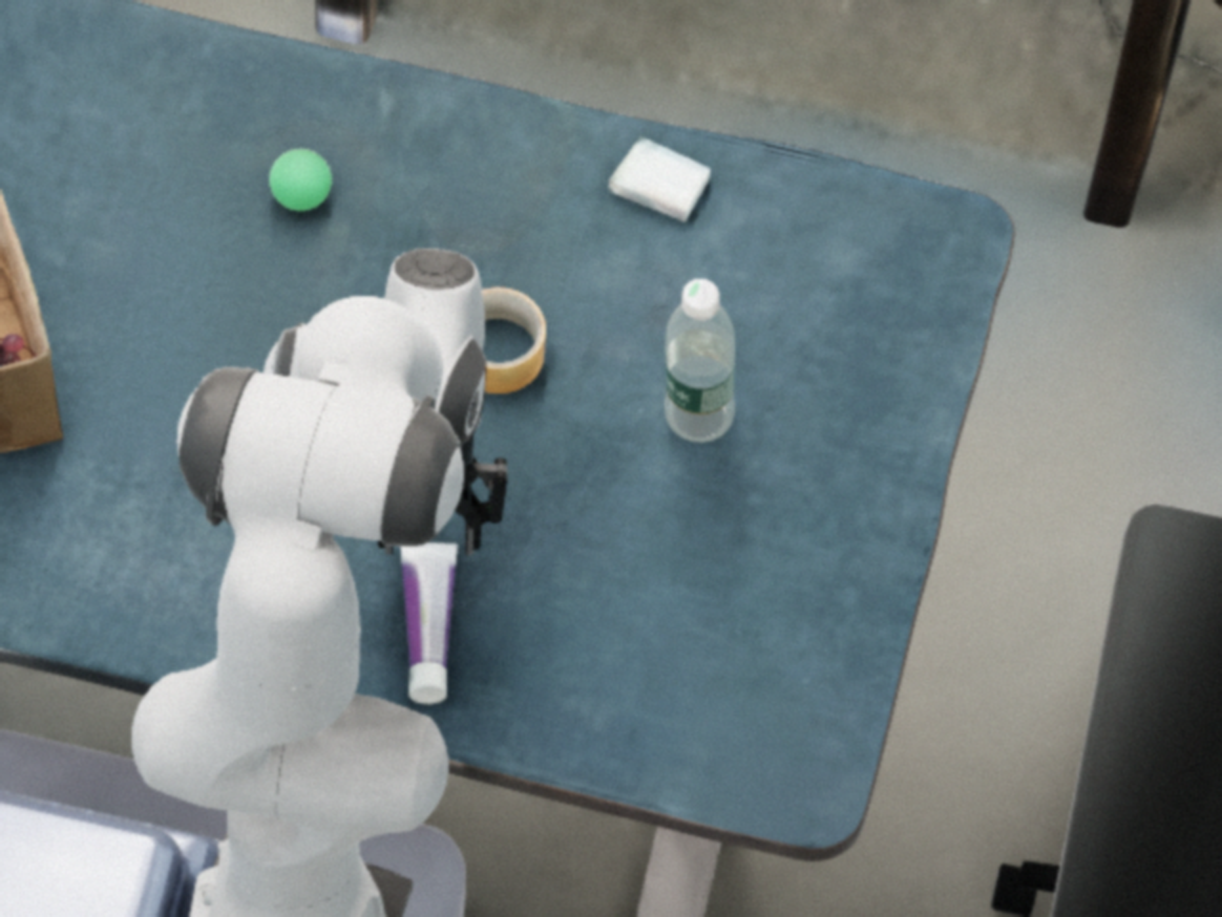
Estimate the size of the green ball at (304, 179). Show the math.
Physical span ~ 5.9 cm
Endpoints: (269, 179), (331, 179)
Apparent span = 331 - 269 = 62 px
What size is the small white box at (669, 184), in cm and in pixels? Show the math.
Physical span ~ 8.2 cm
Endpoints: (622, 162), (698, 197)
Apparent span = sqrt((698 - 622)**2 + (197 - 162)**2) = 84 px
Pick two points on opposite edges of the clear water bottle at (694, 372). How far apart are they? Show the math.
Physical span ~ 6.3 cm
Endpoints: (666, 372), (735, 372)
Apparent span = 735 - 666 = 69 px
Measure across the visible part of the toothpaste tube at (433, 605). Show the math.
Physical span ~ 4.3 cm
Endpoints: (404, 605), (452, 605)
Apparent span = 452 - 404 = 48 px
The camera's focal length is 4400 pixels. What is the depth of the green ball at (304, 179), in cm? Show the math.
Distance = focal length * physical span / apparent span = 4400 * 5.9 / 62 = 418.7 cm
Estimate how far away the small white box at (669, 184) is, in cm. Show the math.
Distance = focal length * physical span / apparent span = 4400 * 8.2 / 84 = 429.5 cm
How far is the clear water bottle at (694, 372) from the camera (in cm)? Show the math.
Distance = focal length * physical span / apparent span = 4400 * 6.3 / 69 = 401.7 cm
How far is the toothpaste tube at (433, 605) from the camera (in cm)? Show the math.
Distance = focal length * physical span / apparent span = 4400 * 4.3 / 48 = 394.2 cm
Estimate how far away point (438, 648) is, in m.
3.970
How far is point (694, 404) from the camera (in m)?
4.052
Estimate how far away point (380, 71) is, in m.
4.305
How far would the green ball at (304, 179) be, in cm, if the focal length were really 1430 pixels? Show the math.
Distance = focal length * physical span / apparent span = 1430 * 5.9 / 62 = 136.1 cm
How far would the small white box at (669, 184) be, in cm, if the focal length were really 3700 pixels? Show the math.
Distance = focal length * physical span / apparent span = 3700 * 8.2 / 84 = 361.2 cm
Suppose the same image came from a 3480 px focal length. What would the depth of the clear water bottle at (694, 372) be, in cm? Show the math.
Distance = focal length * physical span / apparent span = 3480 * 6.3 / 69 = 317.7 cm
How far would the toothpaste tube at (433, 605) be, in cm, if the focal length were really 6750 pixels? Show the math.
Distance = focal length * physical span / apparent span = 6750 * 4.3 / 48 = 604.7 cm
